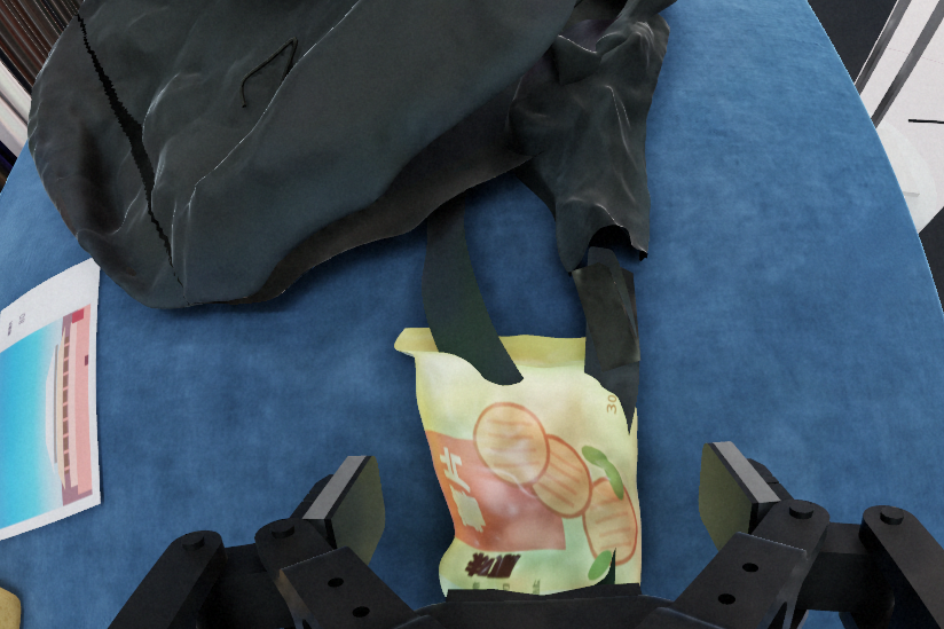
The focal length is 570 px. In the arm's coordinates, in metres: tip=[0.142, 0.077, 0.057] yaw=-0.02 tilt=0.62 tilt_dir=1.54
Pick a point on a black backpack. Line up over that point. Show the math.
Black backpack: pixel (253, 117)
Where the gripper would land: (540, 489)
Error right in the image ≈ -0.120 m
Error up in the image ≈ 0.160 m
Image right, in the arm's axes = (cos(yaw), sin(yaw)) = (cos(-0.02), sin(-0.02)) = (1.000, -0.020)
Image up, in the arm's axes = (-sin(yaw), cos(yaw)) = (0.020, 1.000)
Move = error right * image right + error up * image up = -0.120 * (1.000, -0.020) + 0.160 * (0.020, 1.000) = (-0.117, 0.162) m
New position = tip + move = (0.142, 0.077) + (-0.117, 0.162) = (0.025, 0.239) m
Distance to move = sqrt((-0.117)^2 + 0.162^2) = 0.200 m
Lined up to begin with (within 0.02 m)? 0.200 >= 0.02, so no
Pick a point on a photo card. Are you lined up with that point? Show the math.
Photo card: pixel (39, 388)
Where the gripper would land: (540, 489)
Error right in the image ≈ -0.257 m
Error up in the image ≈ 0.053 m
Image right, in the arm's axes = (cos(yaw), sin(yaw)) = (cos(-0.02), sin(-0.02)) = (1.000, -0.020)
Image up, in the arm's axes = (-sin(yaw), cos(yaw)) = (0.020, 1.000)
Move = error right * image right + error up * image up = -0.257 * (1.000, -0.020) + 0.053 * (0.020, 1.000) = (-0.256, 0.058) m
New position = tip + move = (0.142, 0.077) + (-0.256, 0.058) = (-0.114, 0.135) m
Distance to move = sqrt((-0.256)^2 + 0.058^2) = 0.262 m
Lined up (within 0.02 m)? 0.262 >= 0.02, so no
